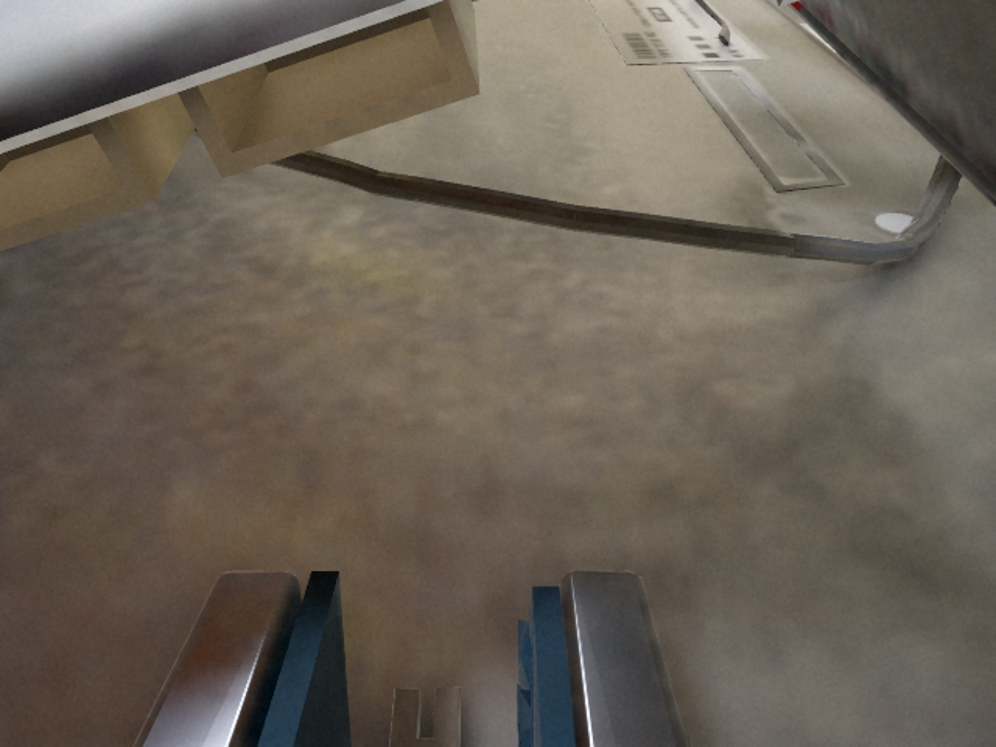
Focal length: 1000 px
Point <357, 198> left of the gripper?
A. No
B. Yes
B
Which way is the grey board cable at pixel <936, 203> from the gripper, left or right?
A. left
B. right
B
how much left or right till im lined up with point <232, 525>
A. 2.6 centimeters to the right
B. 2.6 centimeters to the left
B
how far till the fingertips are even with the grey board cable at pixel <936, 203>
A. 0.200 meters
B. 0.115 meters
B
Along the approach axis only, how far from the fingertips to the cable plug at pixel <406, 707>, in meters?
0.012 meters
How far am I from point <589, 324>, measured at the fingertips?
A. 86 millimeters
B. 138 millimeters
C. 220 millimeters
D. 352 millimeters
A
